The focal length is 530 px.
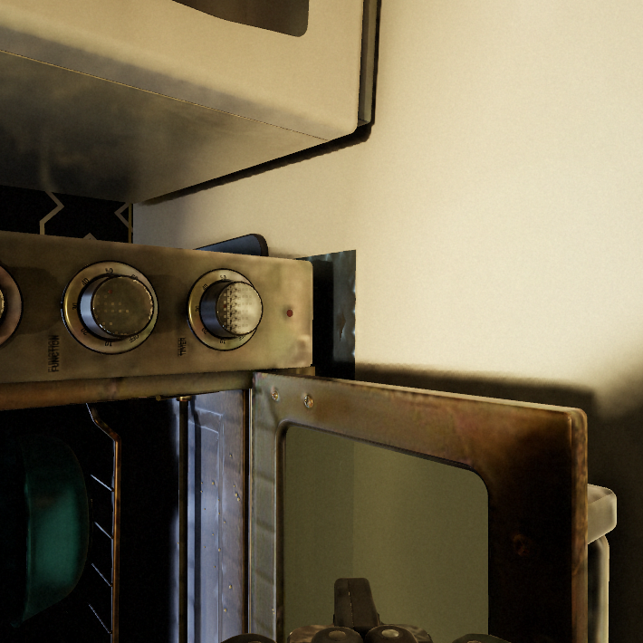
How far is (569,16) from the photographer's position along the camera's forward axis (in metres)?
0.239

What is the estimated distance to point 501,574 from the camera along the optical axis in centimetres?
18.9

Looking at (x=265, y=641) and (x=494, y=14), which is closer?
(x=265, y=641)

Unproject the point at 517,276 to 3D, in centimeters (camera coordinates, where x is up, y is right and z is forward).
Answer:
(2.2, 9.6, 25.8)

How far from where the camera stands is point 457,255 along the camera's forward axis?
11.28 inches

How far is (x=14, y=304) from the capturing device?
0.753 ft

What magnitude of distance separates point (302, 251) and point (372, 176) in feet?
0.286

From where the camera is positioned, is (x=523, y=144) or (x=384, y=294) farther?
(x=384, y=294)

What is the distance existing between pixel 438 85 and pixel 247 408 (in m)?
0.219

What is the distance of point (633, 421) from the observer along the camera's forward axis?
0.216 m

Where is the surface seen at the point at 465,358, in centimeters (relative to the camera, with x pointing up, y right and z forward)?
(-2.0, 7.7, 28.2)

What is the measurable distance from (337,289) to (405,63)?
146 mm

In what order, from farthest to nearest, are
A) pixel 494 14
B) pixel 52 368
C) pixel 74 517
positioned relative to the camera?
pixel 74 517 > pixel 494 14 > pixel 52 368

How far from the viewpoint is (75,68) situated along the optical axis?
0.239 m

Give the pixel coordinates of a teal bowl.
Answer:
(66, 545)

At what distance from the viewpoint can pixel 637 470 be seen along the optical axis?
215 millimetres

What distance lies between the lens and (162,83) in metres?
0.252

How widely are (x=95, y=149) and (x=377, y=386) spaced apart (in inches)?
11.00
